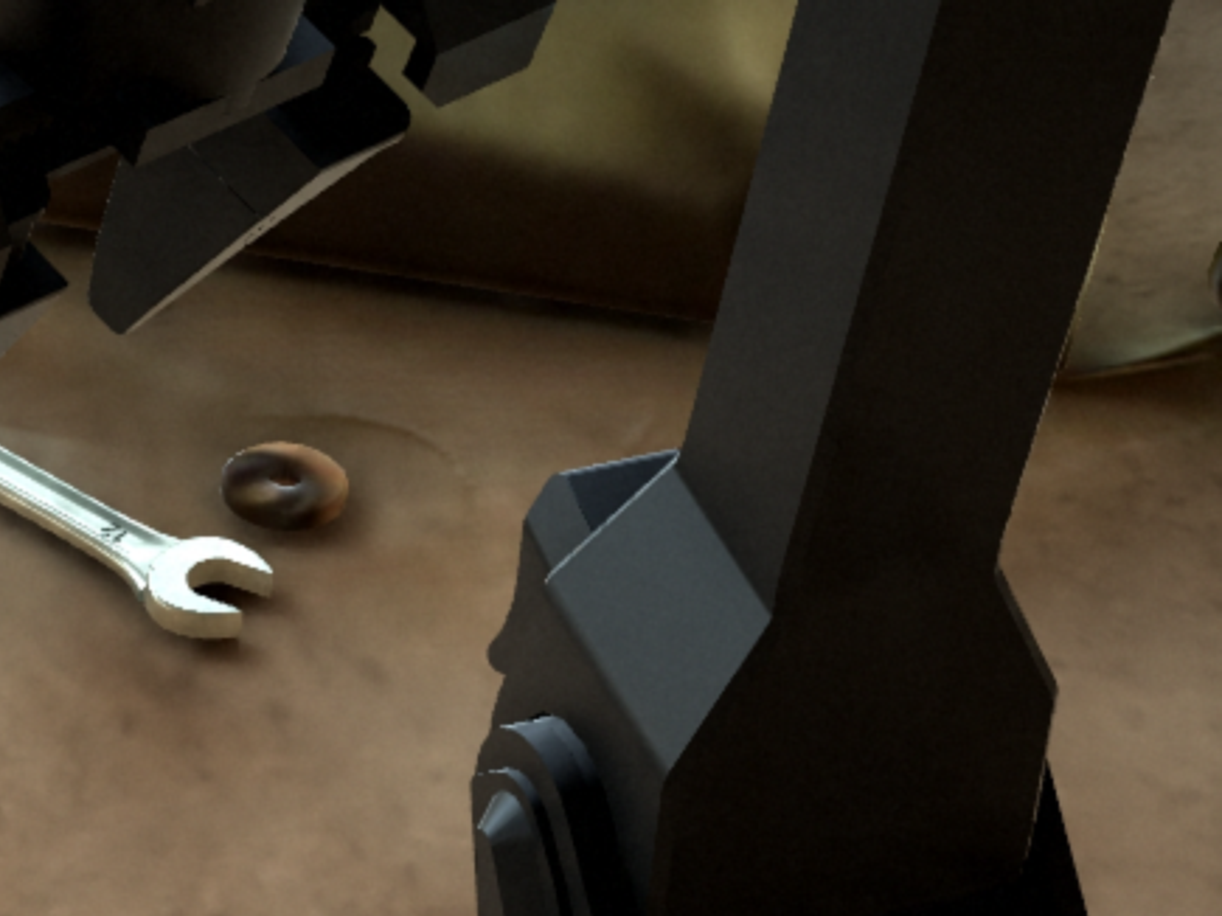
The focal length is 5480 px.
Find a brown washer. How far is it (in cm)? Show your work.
Pixel: (282, 470)
Edges: (221, 486), (348, 486)
Size in the image = 348 - 221 = 127 px
True size ≈ 2.6 cm
Depth = focal length × true size / size in the image = 5480 × 2.6 / 127 = 112.2 cm
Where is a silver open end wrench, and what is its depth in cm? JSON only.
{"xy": [127, 554], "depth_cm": 108.2}
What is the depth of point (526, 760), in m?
0.838
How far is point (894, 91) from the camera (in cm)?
74.0
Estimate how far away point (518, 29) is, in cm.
106.2
